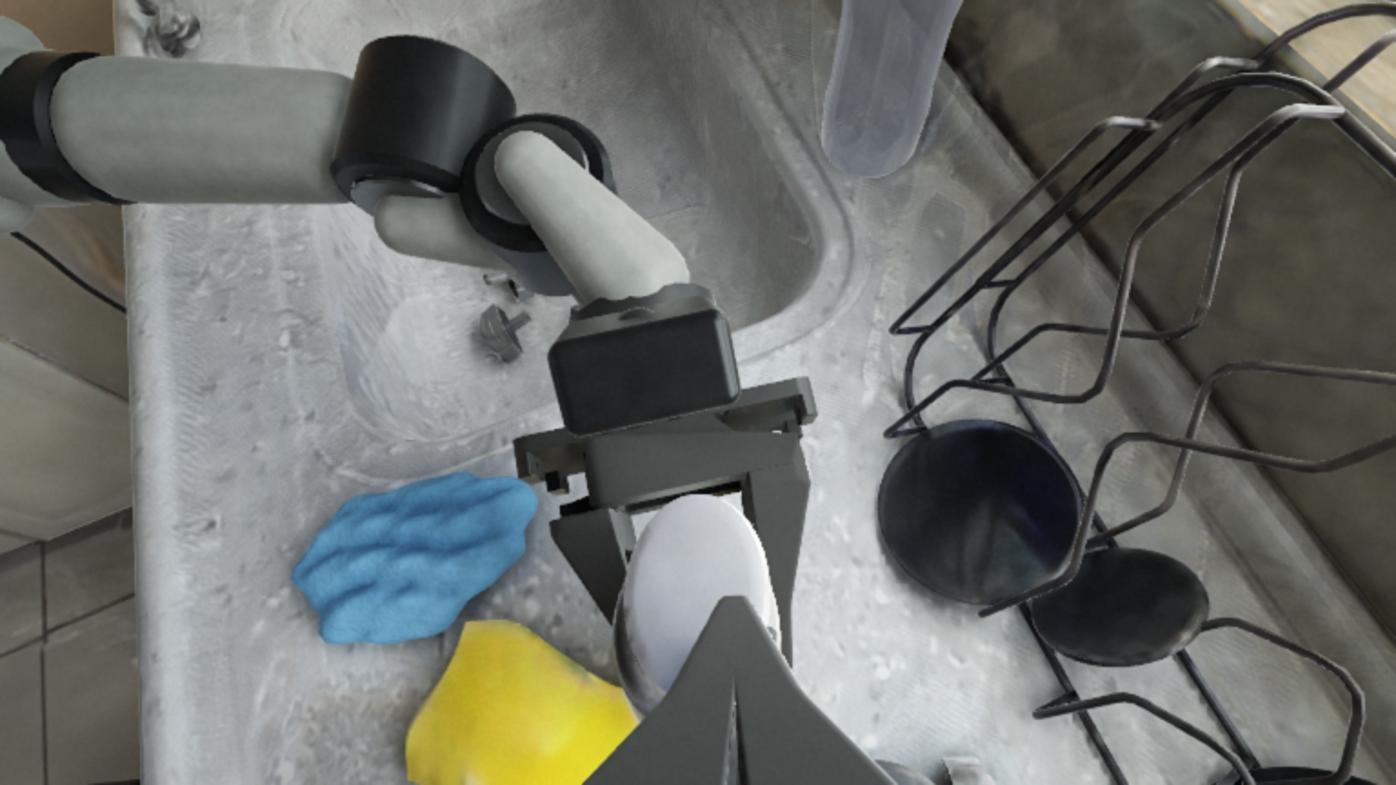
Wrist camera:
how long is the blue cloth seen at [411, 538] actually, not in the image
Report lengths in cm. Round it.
11
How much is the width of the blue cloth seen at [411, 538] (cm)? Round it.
8
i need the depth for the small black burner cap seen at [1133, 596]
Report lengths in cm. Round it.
31
